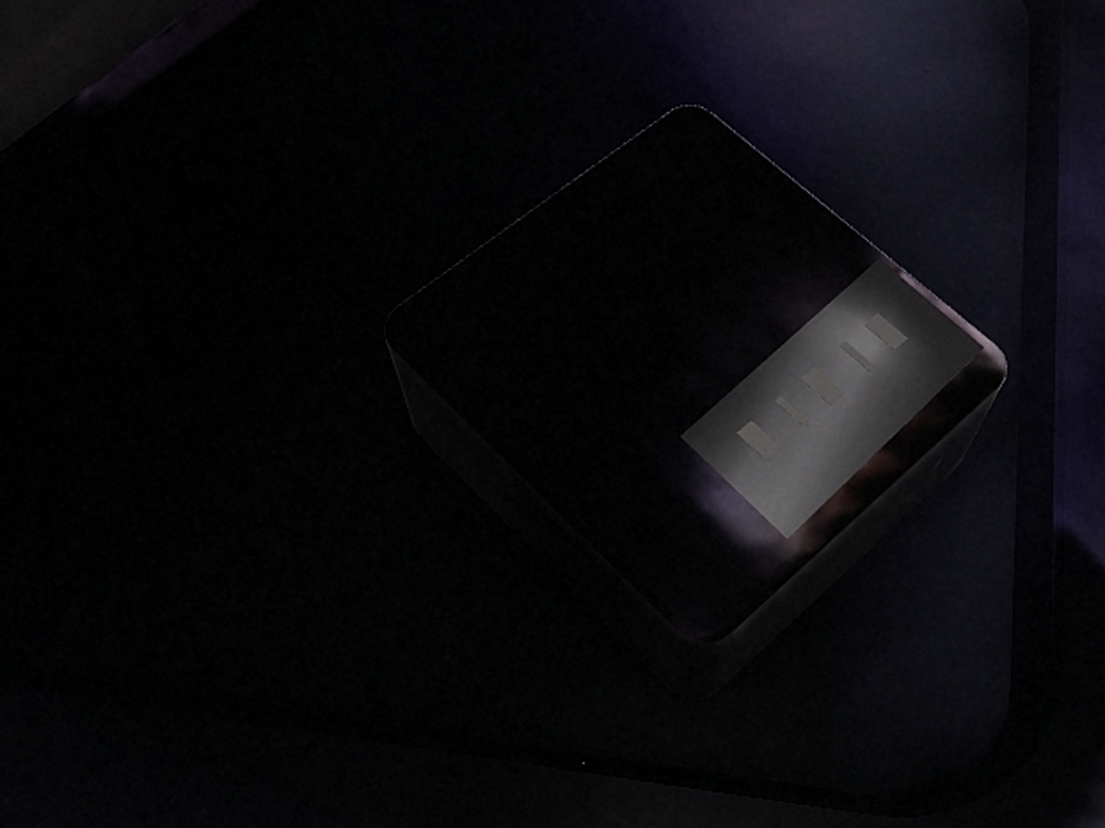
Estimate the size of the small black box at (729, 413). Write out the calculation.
Physical span ≈ 12.2 cm
Opposite edges: (530, 211), (866, 551)
Span in pixels = √((866 - 530)² + (551 - 211)²) = 478 px
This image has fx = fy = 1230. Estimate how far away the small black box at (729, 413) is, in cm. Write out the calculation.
Distance = focal length · physical span / span in pixels = 1230 · 12.2 / 478 = 31.4 cm
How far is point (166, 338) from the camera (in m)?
0.352
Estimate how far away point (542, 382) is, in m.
0.294
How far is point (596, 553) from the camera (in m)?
0.281
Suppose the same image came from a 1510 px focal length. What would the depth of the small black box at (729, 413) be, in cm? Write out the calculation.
Distance = focal length · physical span / span in pixels = 1510 · 12.2 / 478 = 38.5 cm
